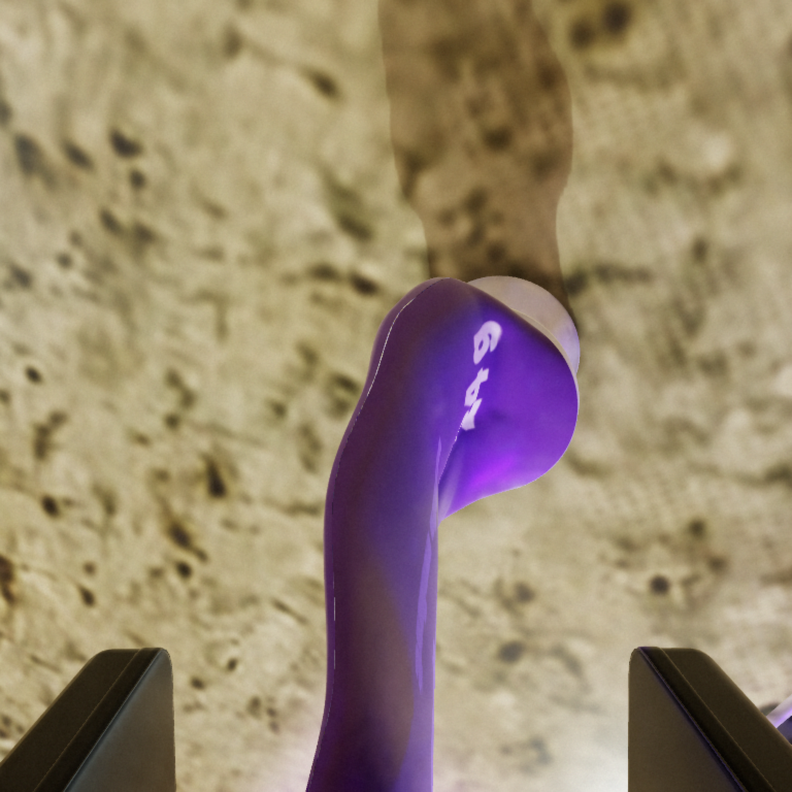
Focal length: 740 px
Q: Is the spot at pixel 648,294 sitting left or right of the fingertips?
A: Right
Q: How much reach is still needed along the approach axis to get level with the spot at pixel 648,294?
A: 7.4 cm
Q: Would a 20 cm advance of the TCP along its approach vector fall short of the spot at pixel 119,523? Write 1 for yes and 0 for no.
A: 0
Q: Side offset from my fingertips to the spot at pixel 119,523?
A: Left 7.2 cm
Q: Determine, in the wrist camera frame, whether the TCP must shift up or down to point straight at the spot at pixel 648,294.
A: Up
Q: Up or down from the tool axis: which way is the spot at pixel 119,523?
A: Down
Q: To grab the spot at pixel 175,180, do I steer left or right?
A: Left
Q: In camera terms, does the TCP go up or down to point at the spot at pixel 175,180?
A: Up
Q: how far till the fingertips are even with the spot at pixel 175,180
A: 9.4 cm
